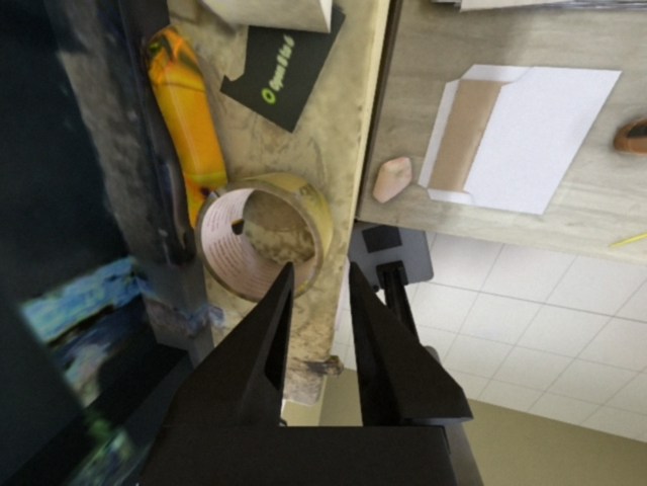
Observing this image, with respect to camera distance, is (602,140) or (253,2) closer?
(253,2)

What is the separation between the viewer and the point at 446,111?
430 millimetres

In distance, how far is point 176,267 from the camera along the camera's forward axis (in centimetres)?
18.3

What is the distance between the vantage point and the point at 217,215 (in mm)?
143

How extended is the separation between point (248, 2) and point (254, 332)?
0.159 m

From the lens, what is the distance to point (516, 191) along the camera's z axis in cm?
45.8

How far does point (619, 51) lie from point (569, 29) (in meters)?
0.091

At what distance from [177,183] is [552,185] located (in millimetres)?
668

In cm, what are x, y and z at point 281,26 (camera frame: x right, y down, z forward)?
(-2.5, -13.0, 12.5)

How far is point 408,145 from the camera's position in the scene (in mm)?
467

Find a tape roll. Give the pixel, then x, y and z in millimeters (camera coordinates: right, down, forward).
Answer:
(212, 219), at (-75, -16, 140)

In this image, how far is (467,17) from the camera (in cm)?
37.3

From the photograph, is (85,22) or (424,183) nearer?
(85,22)

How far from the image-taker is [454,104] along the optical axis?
42.1 cm

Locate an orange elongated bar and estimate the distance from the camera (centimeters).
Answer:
(182,95), 12.7 centimeters

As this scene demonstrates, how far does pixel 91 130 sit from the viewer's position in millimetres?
145

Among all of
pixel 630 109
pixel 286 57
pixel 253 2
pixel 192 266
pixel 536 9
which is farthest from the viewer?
pixel 630 109

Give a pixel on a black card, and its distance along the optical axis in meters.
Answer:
[294, 63], 0.132 meters

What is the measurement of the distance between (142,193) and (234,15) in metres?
0.134

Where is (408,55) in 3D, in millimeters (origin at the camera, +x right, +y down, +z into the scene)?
(168, -369, 407)
